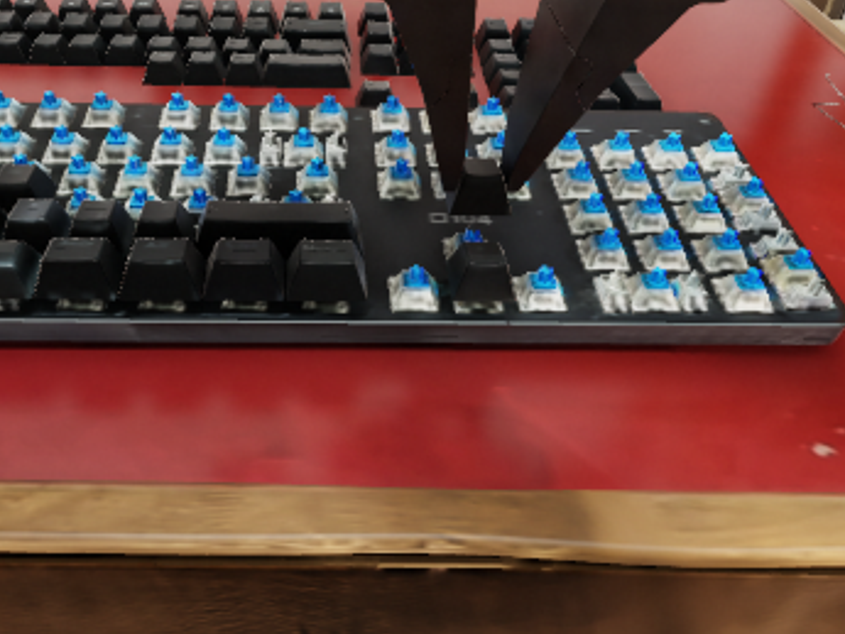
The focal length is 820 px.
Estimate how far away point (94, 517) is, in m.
0.199
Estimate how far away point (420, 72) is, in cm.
19.3
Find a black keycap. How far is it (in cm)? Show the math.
Position in the image: (160, 272)
Edges: (124, 269), (205, 269)
Size in the image = 205 - 124 = 81 px
Actual size: about 2.3 cm
Depth = focal length * actual size / size in the image = 820 * 2.3 / 81 = 23.3 cm
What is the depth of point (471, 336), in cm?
24.3
